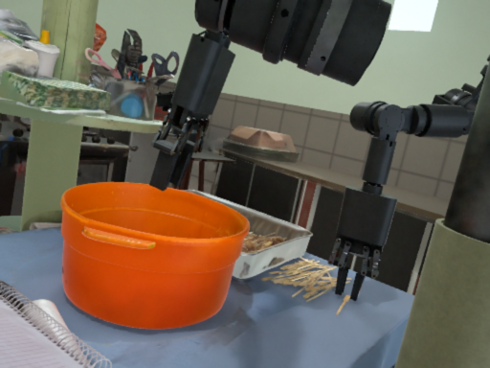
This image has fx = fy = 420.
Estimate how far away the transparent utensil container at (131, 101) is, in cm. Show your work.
Physical size ≈ 6.2 cm
Edge pixels: (116, 105), (144, 105)
Size in pixels = 144 - 116 = 28 px
Depth = focal length × physical size / size in pixels = 420 × 6.2 / 28 = 93.0 cm
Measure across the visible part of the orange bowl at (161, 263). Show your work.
Physical size ≈ 25.1 cm
Edge pixels: (63, 242), (233, 271)
Size in pixels = √((233 - 63)² + (271 - 242)²) = 172 px
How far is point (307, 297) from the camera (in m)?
0.804
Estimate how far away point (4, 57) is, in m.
0.755
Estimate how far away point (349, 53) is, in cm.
30.2
